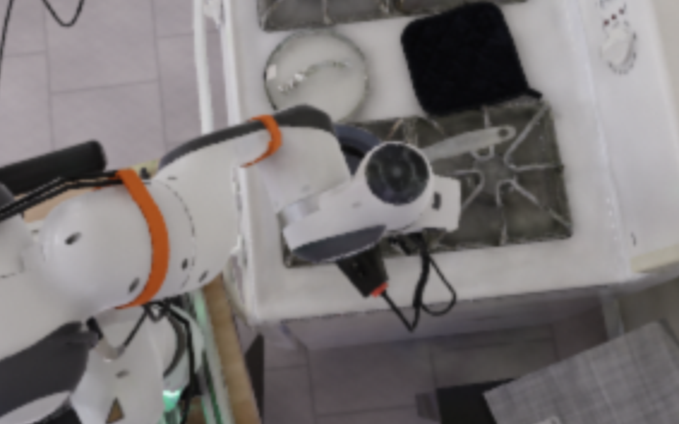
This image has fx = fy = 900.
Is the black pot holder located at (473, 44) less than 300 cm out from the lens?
Yes.
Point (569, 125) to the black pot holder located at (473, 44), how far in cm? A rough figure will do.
Around 20 cm, point to point.
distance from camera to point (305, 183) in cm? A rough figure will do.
It's roughly 99 cm from the lens.
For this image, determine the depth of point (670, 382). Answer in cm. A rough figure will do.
Looks like 150 cm.
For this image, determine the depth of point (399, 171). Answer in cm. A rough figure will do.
96 cm, roughly.
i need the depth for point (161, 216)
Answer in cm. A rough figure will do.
Looks like 76 cm.
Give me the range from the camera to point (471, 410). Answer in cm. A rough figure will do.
The camera is 150 cm from point (471, 410).
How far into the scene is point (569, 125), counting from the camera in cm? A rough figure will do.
Around 142 cm.
